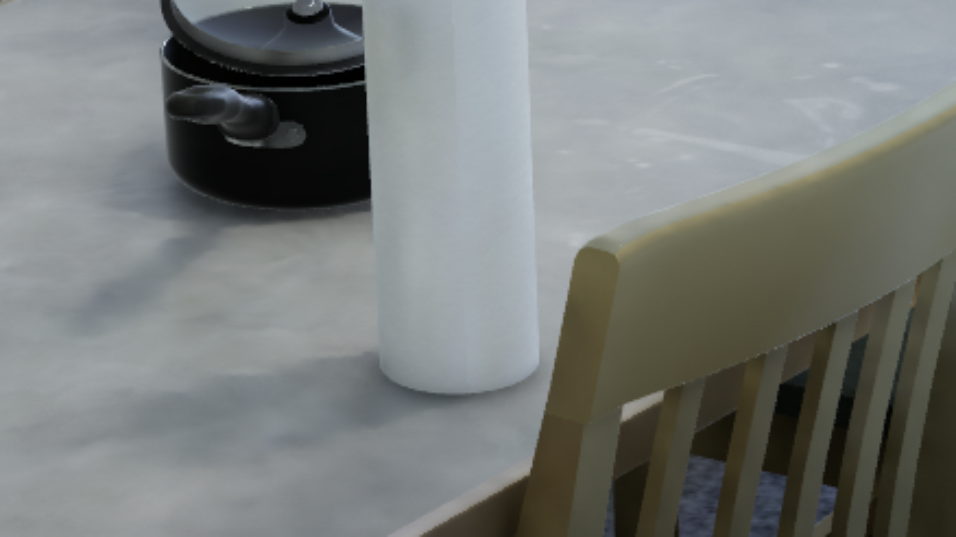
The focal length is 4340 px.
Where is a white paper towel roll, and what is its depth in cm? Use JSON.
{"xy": [417, 138], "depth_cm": 221.3}
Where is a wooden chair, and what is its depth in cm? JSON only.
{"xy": [627, 293], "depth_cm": 207.2}
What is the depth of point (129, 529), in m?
2.11
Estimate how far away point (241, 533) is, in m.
2.10
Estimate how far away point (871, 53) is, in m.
2.75
